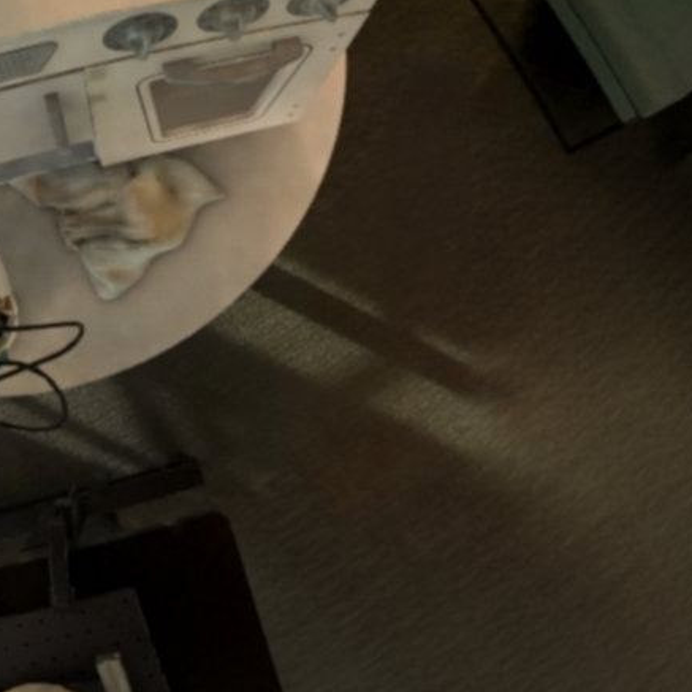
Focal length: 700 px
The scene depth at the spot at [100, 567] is 29.2in.
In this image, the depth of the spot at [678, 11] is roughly 59.4in.
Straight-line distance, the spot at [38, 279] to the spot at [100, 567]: 14.4in.
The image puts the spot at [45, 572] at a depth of 28.4in.
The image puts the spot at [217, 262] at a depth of 34.7in.
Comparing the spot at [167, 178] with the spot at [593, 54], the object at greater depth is the spot at [593, 54].
